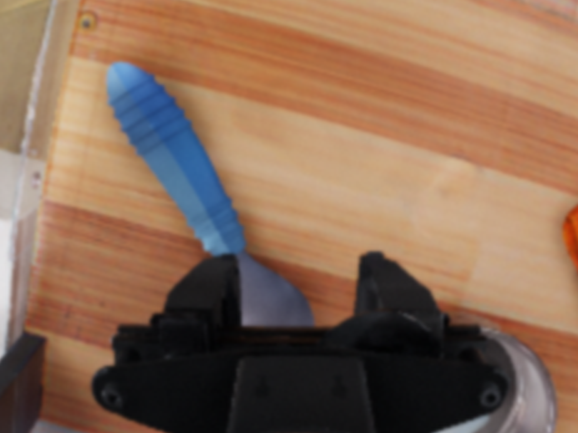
The 3D distance between the spoon at pixel (220, 225) and pixel (188, 78) comes to 5.9 centimetres.
The spoon at pixel (220, 225) sits 25.0 centimetres from the camera.
From the lens, pixel (265, 419) is about 12.3 centimetres away.
Measured from the camera, the farther of pixel (432, 396) and pixel (297, 130) is pixel (297, 130).
Looking through the camera, pixel (524, 409) is about 27.9 centimetres away.
